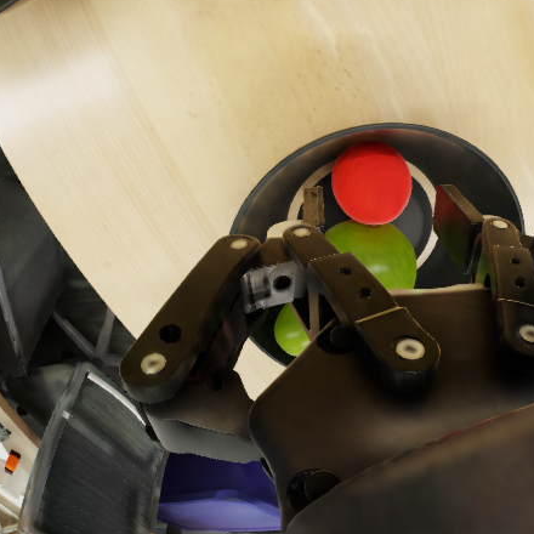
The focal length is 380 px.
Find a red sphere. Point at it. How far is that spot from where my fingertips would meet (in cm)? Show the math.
Where the fingertips would meet: at (376, 206), depth ≈ 16.3 cm
Red sphere: at (367, 186), depth ≈ 18.9 cm
Forward = object depth − fingertip depth = 18.9 − 16.3 = 2.6 cm
Right of the fingertips ≈ -0.1 cm
Down from the fingertips ≈ -1.2 cm
Straight-line distance = √(forward² + right² + down²) = √(2.6² + (-0.1)² + (-1.2)²) = 2.9 cm
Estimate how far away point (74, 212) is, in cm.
23.3
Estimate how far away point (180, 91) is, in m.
0.203
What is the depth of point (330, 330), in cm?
8.1
